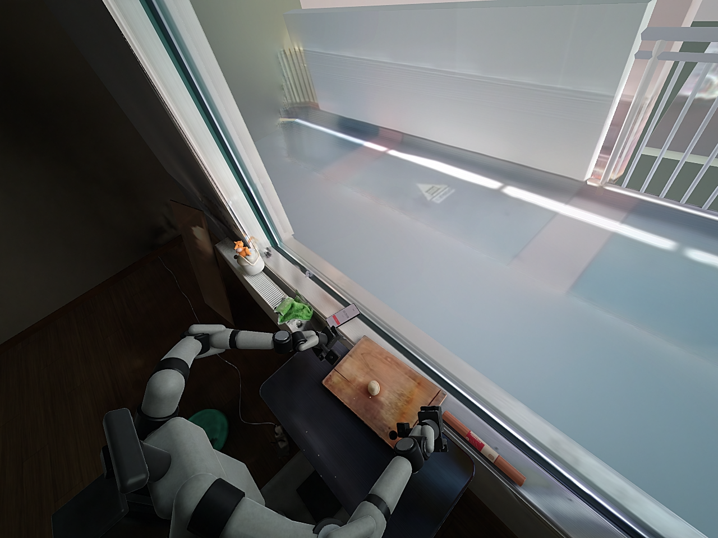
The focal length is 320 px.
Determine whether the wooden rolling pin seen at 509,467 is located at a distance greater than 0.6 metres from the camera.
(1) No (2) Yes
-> 2
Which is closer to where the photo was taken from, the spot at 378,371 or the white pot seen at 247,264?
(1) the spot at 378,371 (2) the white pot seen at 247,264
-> 1
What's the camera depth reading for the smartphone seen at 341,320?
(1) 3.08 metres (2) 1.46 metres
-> 2
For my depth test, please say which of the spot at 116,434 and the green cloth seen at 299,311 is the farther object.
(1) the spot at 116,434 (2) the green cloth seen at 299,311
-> 2
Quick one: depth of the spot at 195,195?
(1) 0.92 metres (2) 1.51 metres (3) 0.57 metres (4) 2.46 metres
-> 4
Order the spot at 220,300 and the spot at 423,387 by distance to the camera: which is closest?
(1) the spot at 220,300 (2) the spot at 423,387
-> 2
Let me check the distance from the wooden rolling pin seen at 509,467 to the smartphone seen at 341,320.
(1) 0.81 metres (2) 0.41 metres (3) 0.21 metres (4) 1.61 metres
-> 1
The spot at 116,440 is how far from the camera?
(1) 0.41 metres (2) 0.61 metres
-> 2
